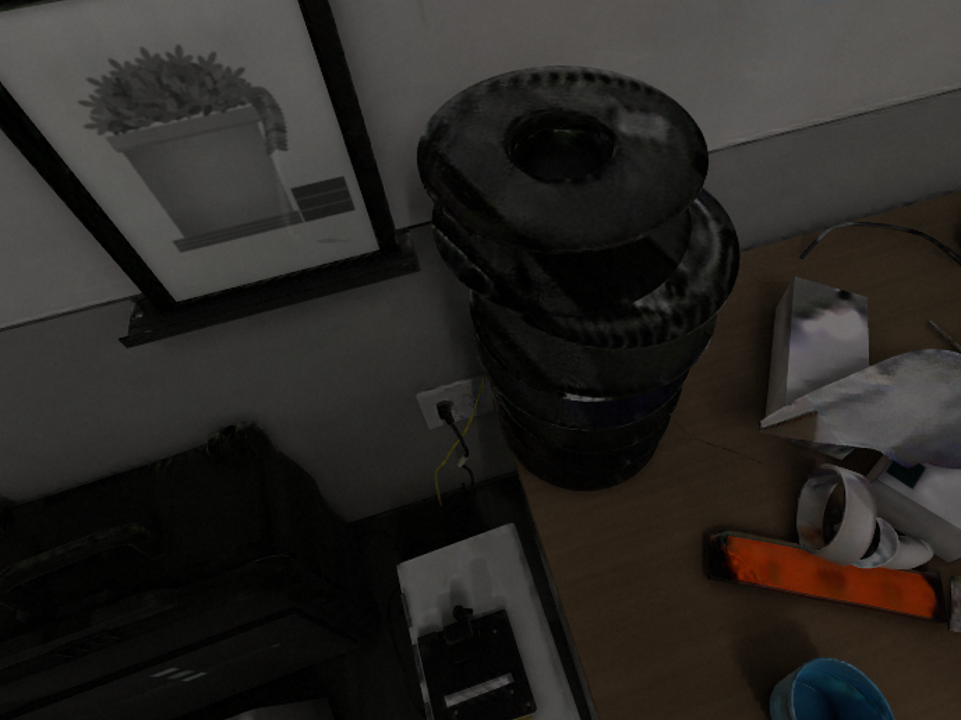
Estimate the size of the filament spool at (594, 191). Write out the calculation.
Actual span ≈ 17.4 cm
Edge pixels: (427, 191), (700, 191)
Apparent span = 700 − 427 = 273 px
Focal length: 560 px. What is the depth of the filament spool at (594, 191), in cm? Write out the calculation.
Depth = focal length × actual span / apparent span = 560 × 17.4 / 273 = 35.7 cm
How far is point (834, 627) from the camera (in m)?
0.546
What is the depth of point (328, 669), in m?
1.160
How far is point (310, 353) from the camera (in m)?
0.782
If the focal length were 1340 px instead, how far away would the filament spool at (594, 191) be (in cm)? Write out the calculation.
Depth = focal length × actual span / apparent span = 1340 × 17.4 / 273 = 85.4 cm
